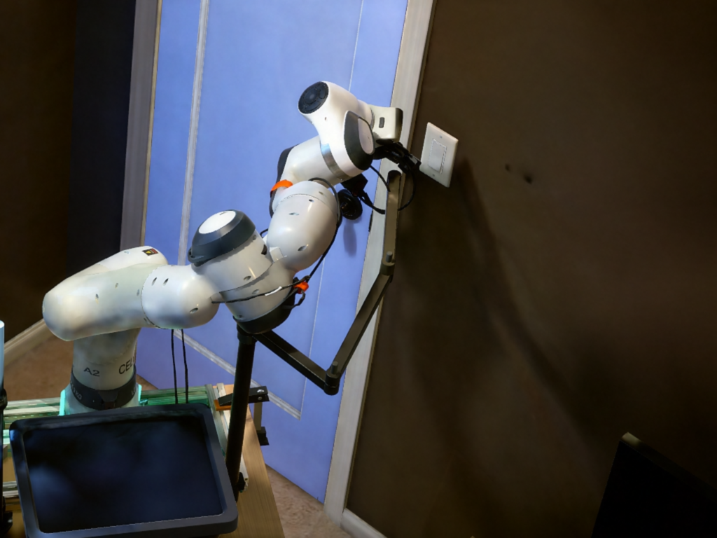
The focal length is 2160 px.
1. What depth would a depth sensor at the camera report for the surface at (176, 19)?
4.50 m
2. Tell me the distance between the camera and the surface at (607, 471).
4.29 m
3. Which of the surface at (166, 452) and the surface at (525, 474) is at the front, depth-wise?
the surface at (166, 452)
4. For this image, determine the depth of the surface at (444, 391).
4.51 m
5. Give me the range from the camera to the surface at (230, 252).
3.56 m
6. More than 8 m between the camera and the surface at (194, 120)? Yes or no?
no
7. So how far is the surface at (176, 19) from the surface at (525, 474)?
1.19 m
